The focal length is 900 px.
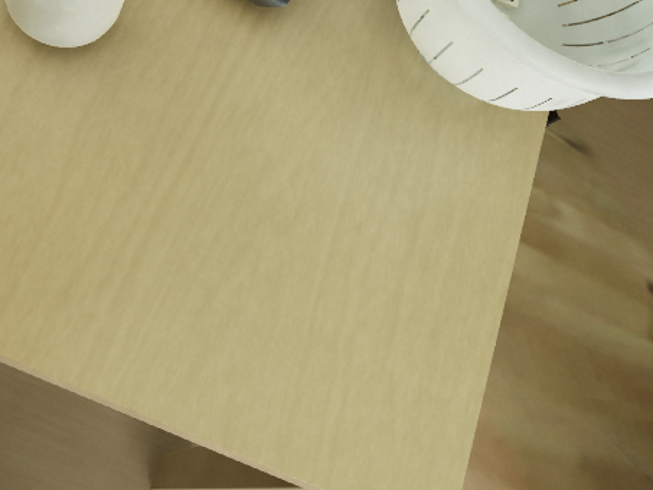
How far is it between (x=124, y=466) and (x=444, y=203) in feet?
2.591

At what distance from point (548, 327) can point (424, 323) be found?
1.019m

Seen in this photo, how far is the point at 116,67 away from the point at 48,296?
0.169 meters

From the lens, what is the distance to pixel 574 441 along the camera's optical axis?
62.91 inches

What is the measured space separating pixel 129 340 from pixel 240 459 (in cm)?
11.0

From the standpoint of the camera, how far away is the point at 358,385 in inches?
25.11

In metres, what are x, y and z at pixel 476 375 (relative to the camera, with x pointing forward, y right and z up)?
(0.674, 0.107, -0.092)

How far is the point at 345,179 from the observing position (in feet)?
2.204

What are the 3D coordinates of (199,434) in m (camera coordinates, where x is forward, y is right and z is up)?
(0.590, -0.081, -0.119)

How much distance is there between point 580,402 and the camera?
5.318ft

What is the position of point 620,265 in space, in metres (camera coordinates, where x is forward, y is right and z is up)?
(1.727, 0.545, -0.034)

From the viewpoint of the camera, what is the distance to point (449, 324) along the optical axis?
0.675 metres

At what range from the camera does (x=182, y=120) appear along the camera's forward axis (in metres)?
0.634

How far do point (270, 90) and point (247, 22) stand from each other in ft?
0.187

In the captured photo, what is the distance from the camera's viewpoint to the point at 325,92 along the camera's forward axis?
68.3cm

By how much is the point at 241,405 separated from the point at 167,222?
5.13 inches

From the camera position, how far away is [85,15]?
0.553m

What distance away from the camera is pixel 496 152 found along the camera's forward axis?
0.728 m
